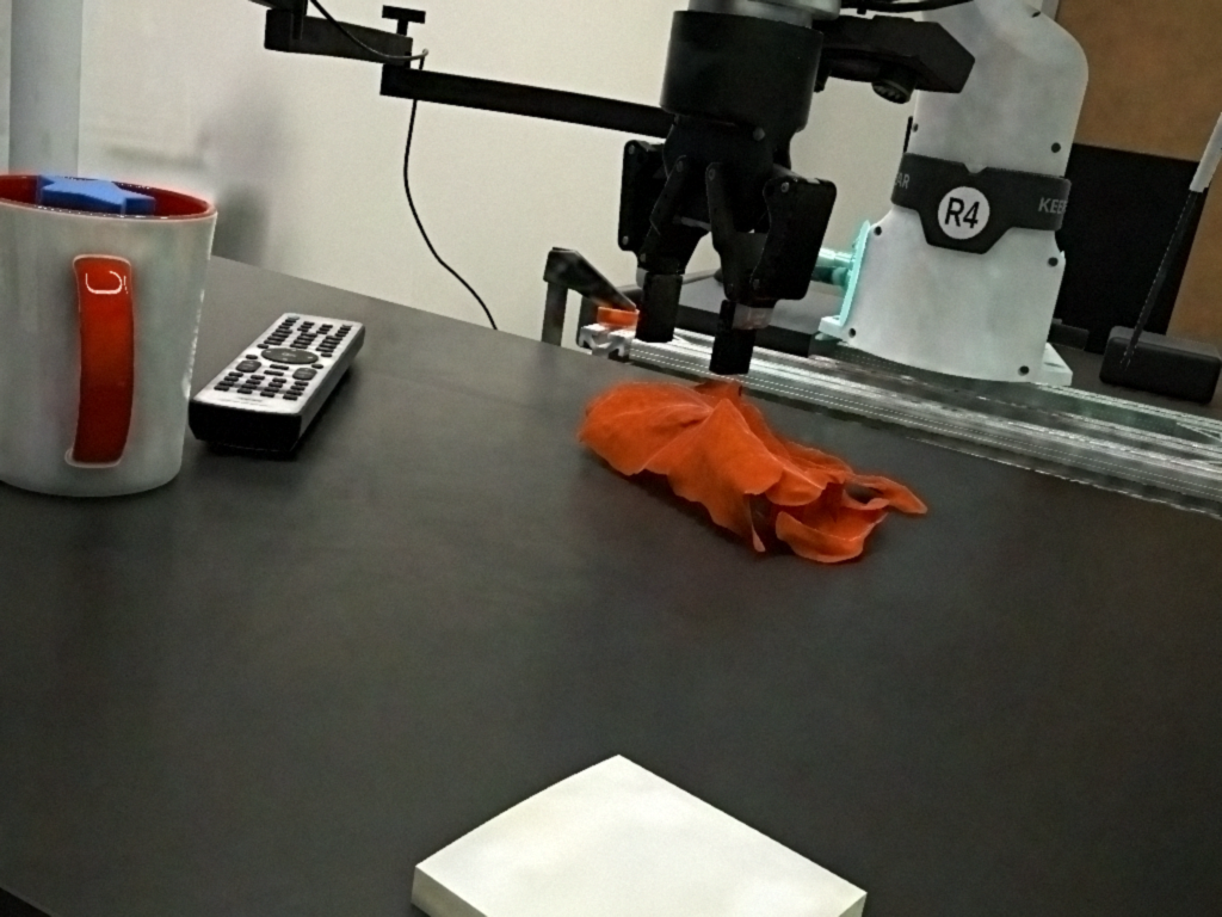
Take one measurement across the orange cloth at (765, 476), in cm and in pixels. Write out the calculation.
Physical size ≈ 15.3 cm
Edge pixels: (612, 388), (867, 534)
Size in the image = √((867 − 612)² + (534 − 388)²) = 294 px
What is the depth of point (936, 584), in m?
0.54
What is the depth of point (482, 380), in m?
0.75
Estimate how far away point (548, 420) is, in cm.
68.4
